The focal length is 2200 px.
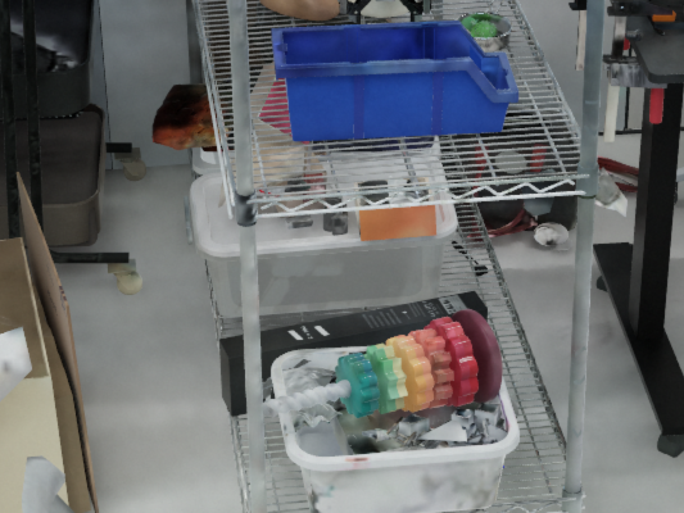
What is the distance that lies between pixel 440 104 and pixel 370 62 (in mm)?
131

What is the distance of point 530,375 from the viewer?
4019mm

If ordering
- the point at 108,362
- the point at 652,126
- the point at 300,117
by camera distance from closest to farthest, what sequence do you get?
the point at 300,117
the point at 652,126
the point at 108,362

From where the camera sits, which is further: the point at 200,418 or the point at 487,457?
the point at 200,418

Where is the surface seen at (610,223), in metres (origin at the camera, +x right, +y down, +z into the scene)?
(0.546, -0.067, 4.476)

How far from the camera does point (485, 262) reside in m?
4.357

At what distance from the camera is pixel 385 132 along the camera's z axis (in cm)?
329.4

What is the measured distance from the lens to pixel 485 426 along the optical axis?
11.309ft

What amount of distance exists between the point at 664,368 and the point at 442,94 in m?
0.882

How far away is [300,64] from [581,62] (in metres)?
0.814

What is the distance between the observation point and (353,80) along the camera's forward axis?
3232 mm

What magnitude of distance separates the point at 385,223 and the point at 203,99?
0.489 metres

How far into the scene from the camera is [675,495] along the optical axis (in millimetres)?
3707

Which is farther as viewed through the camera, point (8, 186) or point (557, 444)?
point (8, 186)

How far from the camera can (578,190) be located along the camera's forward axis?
3.215m

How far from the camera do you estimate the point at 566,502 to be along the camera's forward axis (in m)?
3.506

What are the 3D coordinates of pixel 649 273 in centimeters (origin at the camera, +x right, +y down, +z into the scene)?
(54.6, 3.1, 390.2)
